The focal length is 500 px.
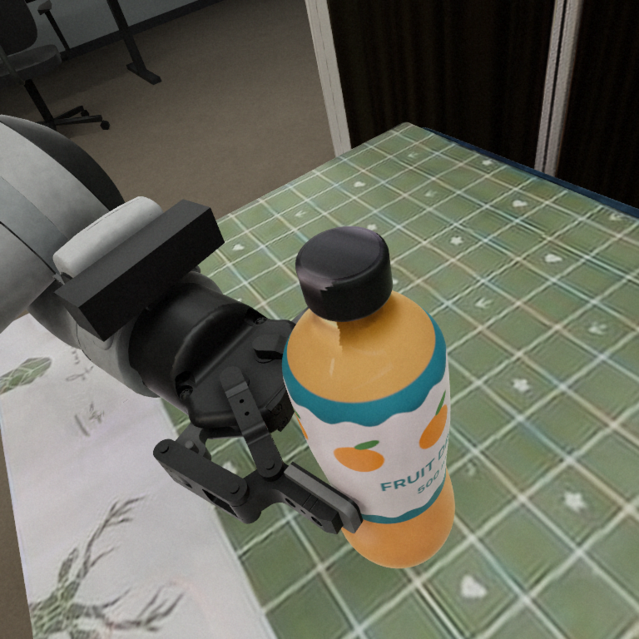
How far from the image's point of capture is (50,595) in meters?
0.39

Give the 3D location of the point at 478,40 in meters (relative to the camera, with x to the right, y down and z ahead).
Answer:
(0.315, -0.552, 0.996)

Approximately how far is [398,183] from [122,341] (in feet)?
1.68

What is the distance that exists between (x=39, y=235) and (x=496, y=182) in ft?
1.83

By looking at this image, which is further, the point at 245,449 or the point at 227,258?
the point at 227,258

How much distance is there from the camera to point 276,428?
27.2 cm

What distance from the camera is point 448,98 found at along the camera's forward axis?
43.53 inches

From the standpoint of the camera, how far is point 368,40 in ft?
3.60

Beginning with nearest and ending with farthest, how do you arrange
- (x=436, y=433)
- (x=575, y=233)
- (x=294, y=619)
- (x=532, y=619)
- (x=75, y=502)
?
(x=436, y=433)
(x=532, y=619)
(x=294, y=619)
(x=75, y=502)
(x=575, y=233)

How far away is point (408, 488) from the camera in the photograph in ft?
0.68

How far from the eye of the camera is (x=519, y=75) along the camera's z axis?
1006mm

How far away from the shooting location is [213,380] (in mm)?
282

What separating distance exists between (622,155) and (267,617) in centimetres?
99.5

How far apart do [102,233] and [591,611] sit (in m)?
0.37

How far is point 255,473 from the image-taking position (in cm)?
24.0

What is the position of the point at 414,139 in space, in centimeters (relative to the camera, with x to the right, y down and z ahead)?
(14.9, -28.2, 78.9)

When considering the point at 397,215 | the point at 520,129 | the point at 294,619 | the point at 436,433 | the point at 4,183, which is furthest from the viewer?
the point at 520,129

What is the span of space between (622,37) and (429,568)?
0.93 metres

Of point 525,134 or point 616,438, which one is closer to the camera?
point 616,438

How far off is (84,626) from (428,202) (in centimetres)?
57.4

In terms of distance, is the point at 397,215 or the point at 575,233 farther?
the point at 397,215

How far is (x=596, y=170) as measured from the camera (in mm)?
1015

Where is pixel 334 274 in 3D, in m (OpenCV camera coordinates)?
(0.004, -0.013, 0.150)
